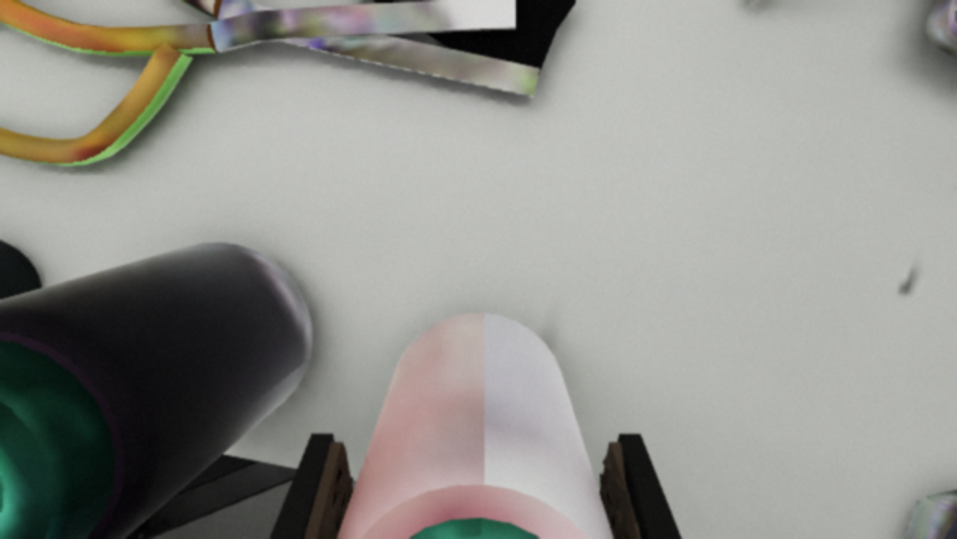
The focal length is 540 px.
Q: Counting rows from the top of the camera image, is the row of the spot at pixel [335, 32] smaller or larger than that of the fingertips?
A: smaller
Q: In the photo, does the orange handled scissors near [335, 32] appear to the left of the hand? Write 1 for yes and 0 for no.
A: 1
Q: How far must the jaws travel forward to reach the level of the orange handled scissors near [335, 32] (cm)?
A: 12.1 cm
